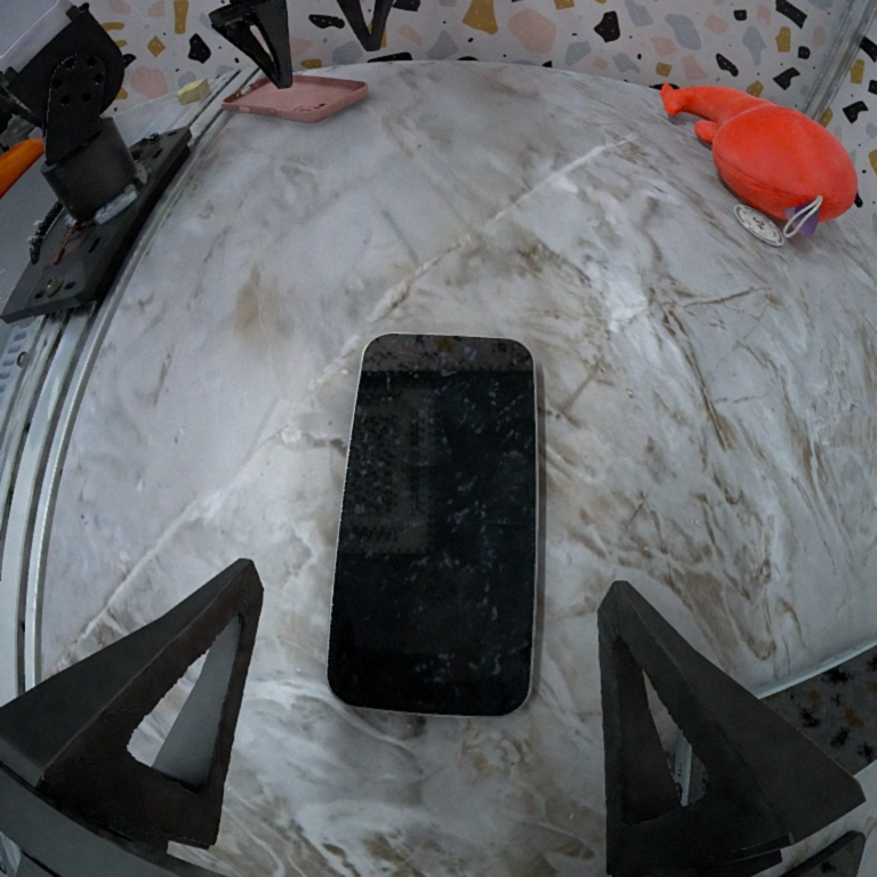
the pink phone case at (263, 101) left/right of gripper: Left
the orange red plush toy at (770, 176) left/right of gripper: Right
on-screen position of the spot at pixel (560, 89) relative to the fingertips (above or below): Above
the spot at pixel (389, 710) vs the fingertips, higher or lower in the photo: Lower
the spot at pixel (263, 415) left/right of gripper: Left
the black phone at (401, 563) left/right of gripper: Left
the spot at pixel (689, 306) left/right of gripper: Right
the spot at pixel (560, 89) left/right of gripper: Right
